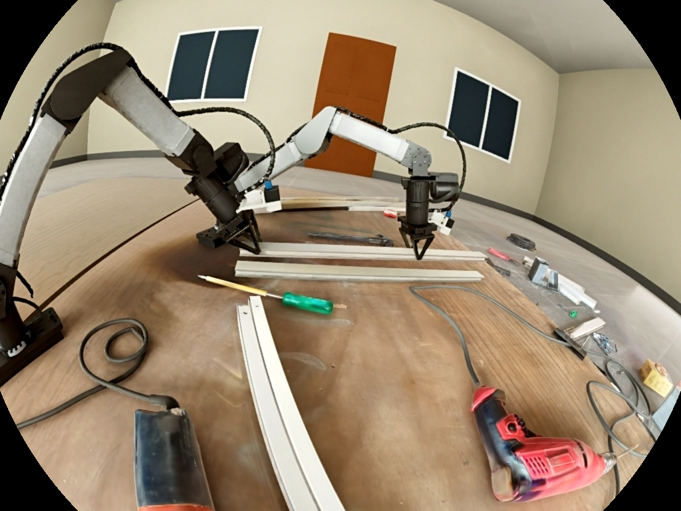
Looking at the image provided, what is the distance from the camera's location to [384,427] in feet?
0.83

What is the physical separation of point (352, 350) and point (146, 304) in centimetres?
37.4

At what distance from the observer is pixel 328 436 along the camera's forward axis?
0.771ft

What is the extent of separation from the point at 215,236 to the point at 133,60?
0.48 m

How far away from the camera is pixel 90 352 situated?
221 mm

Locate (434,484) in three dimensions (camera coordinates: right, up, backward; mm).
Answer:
(103, -250, -181)

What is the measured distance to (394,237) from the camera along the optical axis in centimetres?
96.9

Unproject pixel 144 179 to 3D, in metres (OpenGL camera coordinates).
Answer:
(-1.357, 0.523, -1.327)

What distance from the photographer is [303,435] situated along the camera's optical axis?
0.638 ft

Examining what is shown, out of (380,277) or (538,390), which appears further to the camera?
(380,277)

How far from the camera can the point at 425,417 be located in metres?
0.27

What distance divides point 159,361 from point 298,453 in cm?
23.2

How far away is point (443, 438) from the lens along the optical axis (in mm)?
239

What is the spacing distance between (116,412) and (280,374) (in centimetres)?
22.0

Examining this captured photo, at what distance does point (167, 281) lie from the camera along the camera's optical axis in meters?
0.43

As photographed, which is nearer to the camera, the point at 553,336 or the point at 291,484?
the point at 291,484

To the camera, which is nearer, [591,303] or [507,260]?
[591,303]
